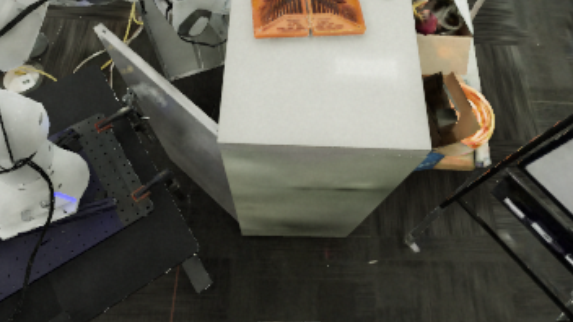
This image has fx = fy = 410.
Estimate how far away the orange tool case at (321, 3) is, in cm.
103.8
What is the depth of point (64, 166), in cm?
86.9
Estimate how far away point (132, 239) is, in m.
0.958
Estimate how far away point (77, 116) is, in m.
1.073
